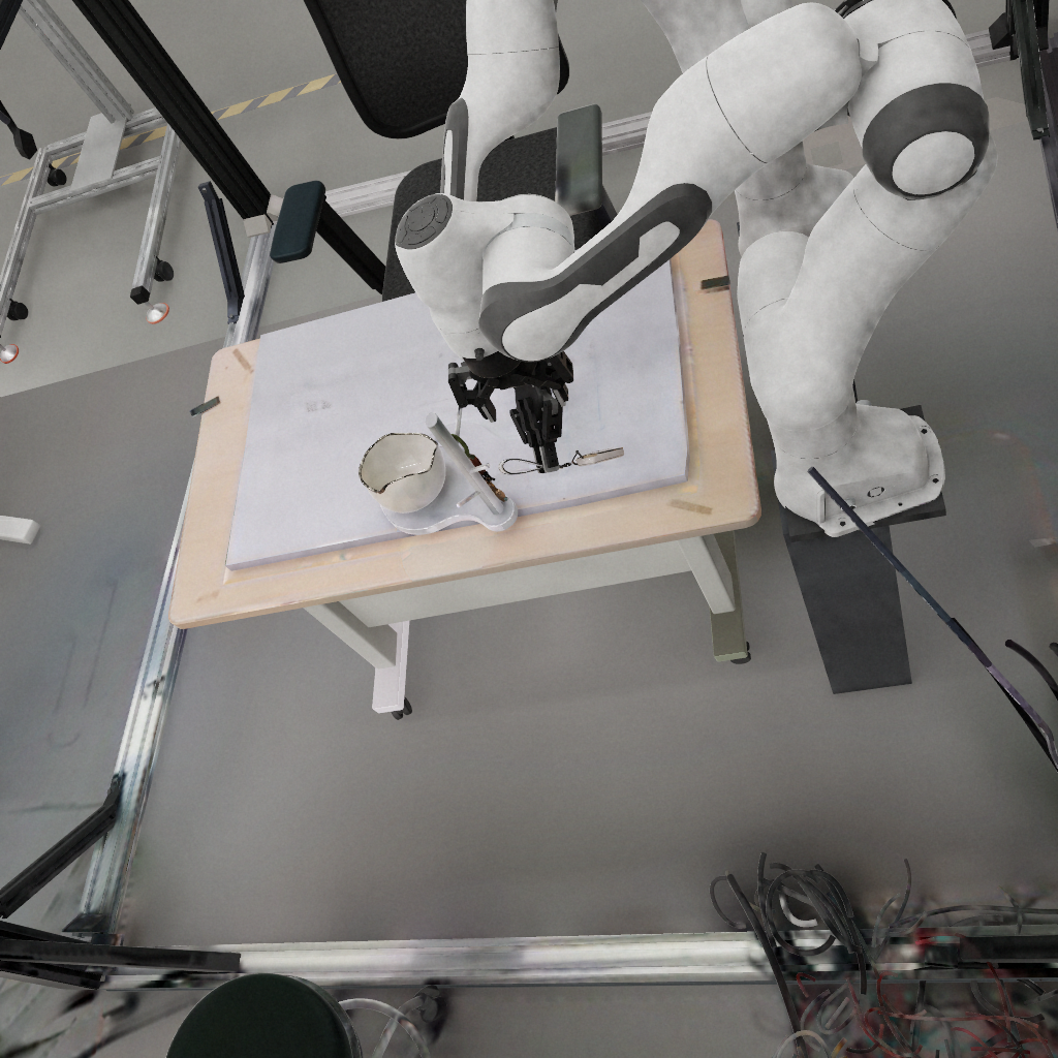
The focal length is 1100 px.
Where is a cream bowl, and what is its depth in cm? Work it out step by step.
Position in the image: (396, 471)
Edge pixels: (375, 499), (434, 440)
Span in pixels = sqrt((434 - 375)^2 + (499 - 440)^2) = 83 px
Actual span ≈ 13.3 cm
Depth = focal length * actual span / span in pixels = 1100 * 13.3 / 83 = 176.3 cm
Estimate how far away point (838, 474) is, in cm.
142.2
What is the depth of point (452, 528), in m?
1.748
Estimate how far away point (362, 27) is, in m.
2.253
